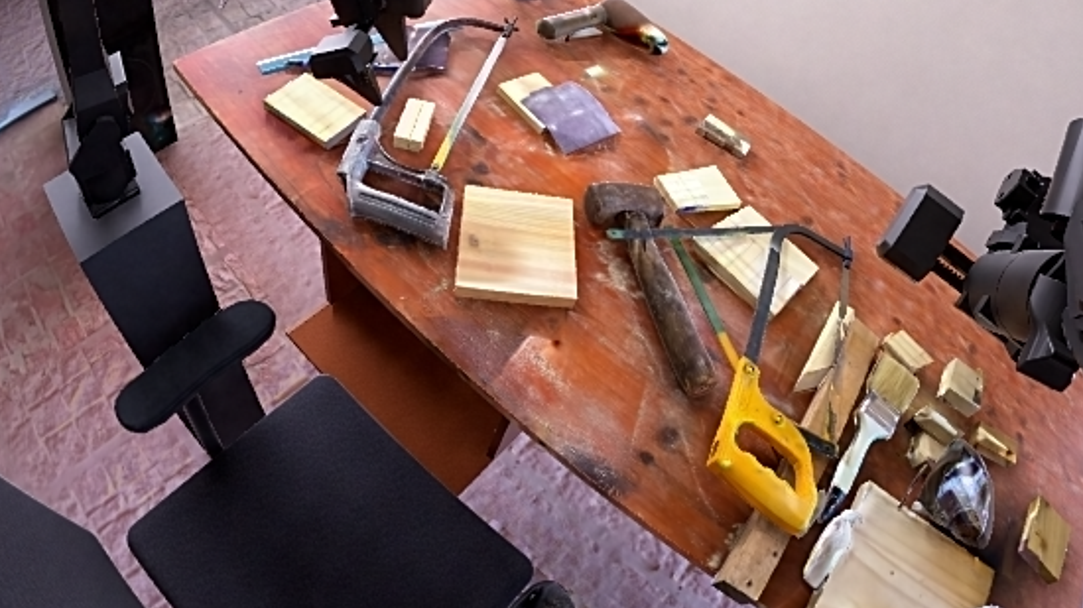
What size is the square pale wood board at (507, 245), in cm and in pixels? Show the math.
True span: about 12.2 cm
Opposite edges: (459, 240), (574, 252)
Span in pixels = sqrt((574 - 459)^2 + (252 - 240)^2) = 116 px
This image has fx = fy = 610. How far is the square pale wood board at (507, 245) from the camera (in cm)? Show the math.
Distance = focal length * true span / span in pixels = 610 * 12.2 / 116 = 64.2 cm
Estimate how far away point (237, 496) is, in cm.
68.0
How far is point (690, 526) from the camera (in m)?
0.497
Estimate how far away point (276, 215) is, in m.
1.528
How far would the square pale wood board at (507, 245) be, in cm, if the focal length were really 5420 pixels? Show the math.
Distance = focal length * true span / span in pixels = 5420 * 12.2 / 116 = 570.0 cm
